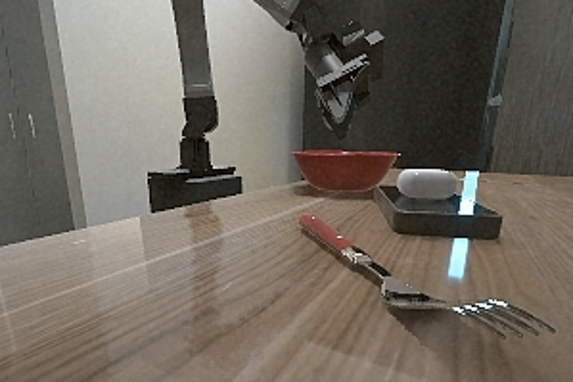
1. Along its longest axis, how long is the red bowl? Say it as you would aloud.
One hundred twenty-three millimetres
